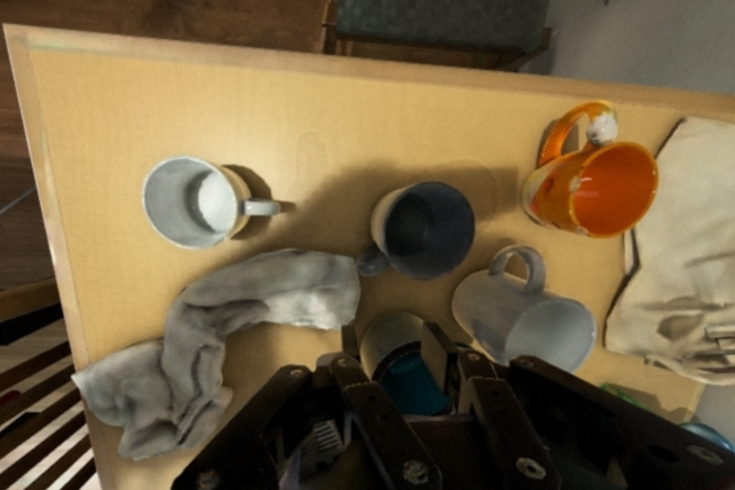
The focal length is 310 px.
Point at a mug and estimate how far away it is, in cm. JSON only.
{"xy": [211, 195], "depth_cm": 32.9}
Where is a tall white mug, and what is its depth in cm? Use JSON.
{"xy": [498, 323], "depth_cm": 28.6}
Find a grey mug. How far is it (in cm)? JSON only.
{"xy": [444, 222], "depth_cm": 33.0}
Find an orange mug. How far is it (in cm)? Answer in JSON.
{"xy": [579, 204], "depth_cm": 35.0}
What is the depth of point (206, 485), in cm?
6.9
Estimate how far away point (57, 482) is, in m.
1.308
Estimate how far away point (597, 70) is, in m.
0.676
